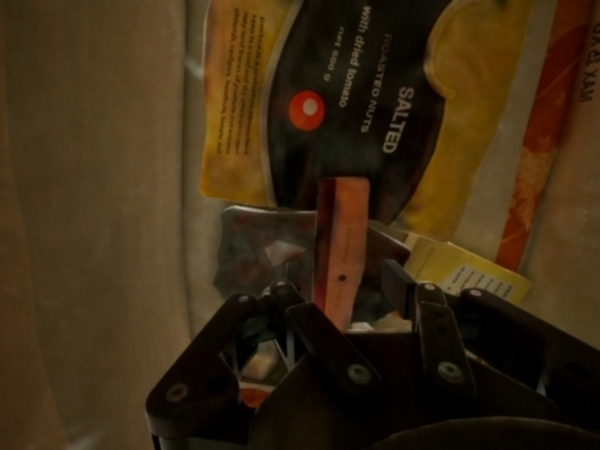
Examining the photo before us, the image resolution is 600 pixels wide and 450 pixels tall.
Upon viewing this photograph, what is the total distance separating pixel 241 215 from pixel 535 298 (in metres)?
0.293

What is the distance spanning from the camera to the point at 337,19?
4.39 inches

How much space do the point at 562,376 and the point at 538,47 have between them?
0.843ft

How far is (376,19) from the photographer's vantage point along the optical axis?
11.1 centimetres

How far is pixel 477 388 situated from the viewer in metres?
0.069

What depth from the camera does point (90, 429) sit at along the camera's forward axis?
142mm

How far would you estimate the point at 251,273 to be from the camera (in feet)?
0.724

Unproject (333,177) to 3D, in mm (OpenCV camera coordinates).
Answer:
(19, -26, 137)

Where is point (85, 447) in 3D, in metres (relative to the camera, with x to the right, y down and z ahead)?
(-0.119, 0.124, 0.138)

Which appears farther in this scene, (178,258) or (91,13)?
(178,258)

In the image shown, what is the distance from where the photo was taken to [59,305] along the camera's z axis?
0.394 feet

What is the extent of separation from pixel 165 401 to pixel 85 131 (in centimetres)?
12.7

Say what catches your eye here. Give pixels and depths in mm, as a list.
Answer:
- orange snack bar [343,233]: 146 mm

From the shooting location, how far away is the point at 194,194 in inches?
9.65

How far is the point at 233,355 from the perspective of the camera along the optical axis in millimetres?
94

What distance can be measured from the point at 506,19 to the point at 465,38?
21mm

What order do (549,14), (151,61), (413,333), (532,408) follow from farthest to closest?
(549,14) → (151,61) → (413,333) → (532,408)

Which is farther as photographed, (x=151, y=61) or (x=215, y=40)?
(x=151, y=61)
